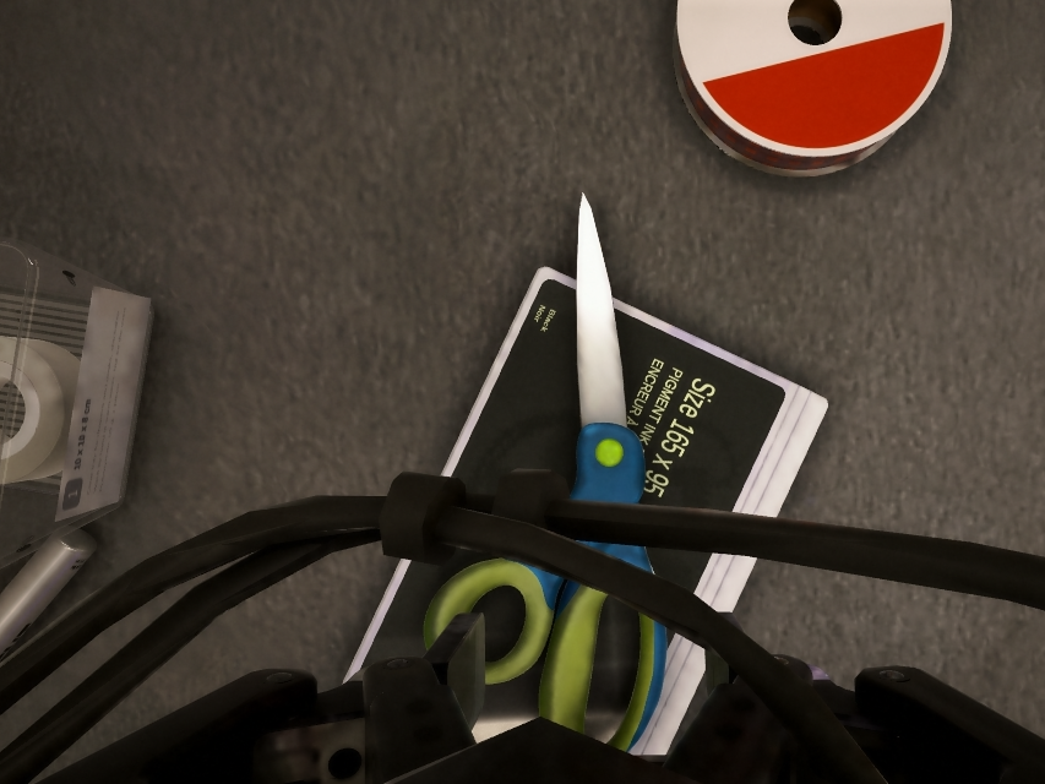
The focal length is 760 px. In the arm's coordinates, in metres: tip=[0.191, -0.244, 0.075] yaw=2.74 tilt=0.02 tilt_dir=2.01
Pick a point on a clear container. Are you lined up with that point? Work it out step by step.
Clear container: pixel (83, 344)
Going straight down, the gripper lands at: (599, 570)
Error right in the picture ≈ -0.165 m
Error up in the picture ≈ 0.077 m
Picture right, in the arm's axes = (cos(yaw), sin(yaw)) = (cos(2.74), sin(2.74)) = (-0.920, 0.391)
Picture up, in the arm's axes = (-sin(yaw), cos(yaw)) = (-0.391, -0.920)
Move = error right · picture right + error up · picture up = -0.165 · (-0.920, 0.391) + 0.077 · (-0.391, -0.920) = (0.122, -0.135) m
New position = tip + move = (0.191, -0.244) + (0.122, -0.135) = (0.313, -0.379) m
Length of the move = √(0.122² + (-0.135)²) = 0.182 m
Lined up (within 0.02 m)? 0.182 ≥ 0.02, so no
